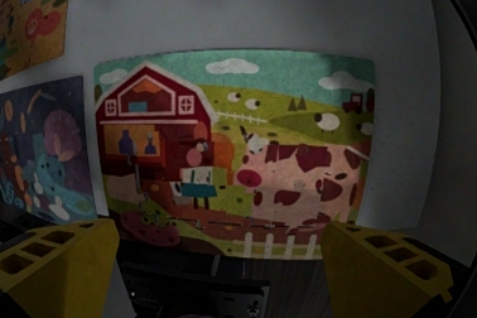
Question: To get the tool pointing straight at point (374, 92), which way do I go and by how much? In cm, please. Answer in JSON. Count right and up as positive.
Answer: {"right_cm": 15.5, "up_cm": 4.8}

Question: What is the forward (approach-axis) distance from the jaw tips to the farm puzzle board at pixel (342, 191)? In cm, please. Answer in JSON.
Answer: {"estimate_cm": 11.0}

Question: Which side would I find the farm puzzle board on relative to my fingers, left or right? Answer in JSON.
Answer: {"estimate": "right"}

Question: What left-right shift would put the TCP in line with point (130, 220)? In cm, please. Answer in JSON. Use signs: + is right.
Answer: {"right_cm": -11.4}

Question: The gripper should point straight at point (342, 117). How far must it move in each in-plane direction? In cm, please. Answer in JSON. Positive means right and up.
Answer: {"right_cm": 12.0, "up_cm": 1.9}

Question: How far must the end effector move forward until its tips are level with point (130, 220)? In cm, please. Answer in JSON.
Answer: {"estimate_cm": 13.7}

